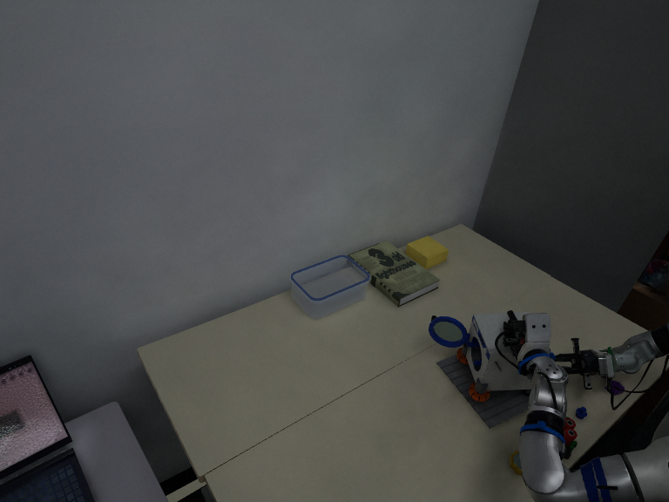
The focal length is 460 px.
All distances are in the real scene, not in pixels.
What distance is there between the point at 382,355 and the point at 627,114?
105.8 centimetres

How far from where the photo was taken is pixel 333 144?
123.6 centimetres

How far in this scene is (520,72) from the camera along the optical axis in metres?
1.52

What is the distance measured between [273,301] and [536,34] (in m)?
1.16

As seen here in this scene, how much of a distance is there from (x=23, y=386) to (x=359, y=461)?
2.467 feet

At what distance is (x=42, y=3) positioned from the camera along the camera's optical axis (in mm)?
746

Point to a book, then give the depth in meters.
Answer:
(400,274), 1.394 meters

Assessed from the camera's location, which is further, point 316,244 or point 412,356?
point 316,244

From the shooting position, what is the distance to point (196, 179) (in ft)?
3.48

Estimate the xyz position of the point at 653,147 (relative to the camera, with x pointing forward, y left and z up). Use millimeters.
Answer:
(1418, -976, 316)

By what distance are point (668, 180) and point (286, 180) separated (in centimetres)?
118.1

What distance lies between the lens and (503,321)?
1.06 meters

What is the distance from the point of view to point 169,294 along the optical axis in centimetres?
118.1

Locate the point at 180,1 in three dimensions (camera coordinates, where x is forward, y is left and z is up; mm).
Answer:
(857, 284, 461)

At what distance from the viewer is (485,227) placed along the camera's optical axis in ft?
6.01

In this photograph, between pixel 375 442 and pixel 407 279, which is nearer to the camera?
pixel 375 442

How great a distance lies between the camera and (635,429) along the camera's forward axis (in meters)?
1.95

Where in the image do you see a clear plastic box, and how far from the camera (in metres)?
[321,311], 1.250 metres

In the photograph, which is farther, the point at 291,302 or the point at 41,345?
the point at 291,302
